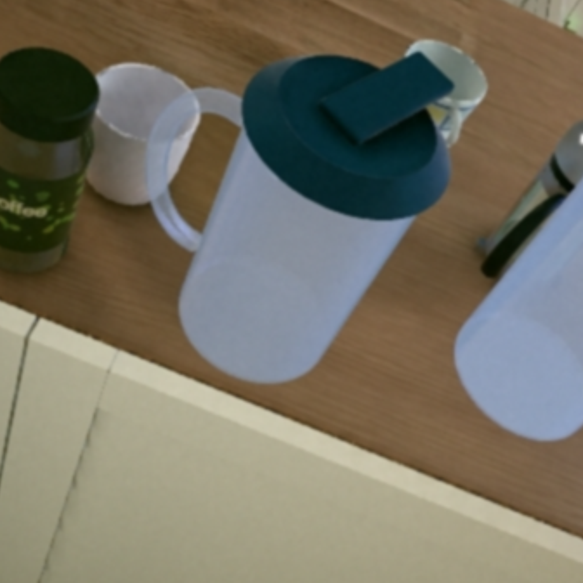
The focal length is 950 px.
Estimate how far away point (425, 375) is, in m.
0.737
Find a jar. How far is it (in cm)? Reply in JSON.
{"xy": [26, 207], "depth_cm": 60.8}
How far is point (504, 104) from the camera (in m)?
0.981
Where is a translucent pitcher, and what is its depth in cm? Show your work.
Pixel: (368, 124)
Endpoints: (248, 136), (442, 136)
Size in the image = 442 − 248 = 194 px
Physical size ≈ 11.8 cm
Depth = focal length × physical size / size in the image = 950 × 11.8 / 194 = 57.8 cm
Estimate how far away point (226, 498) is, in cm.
75.9
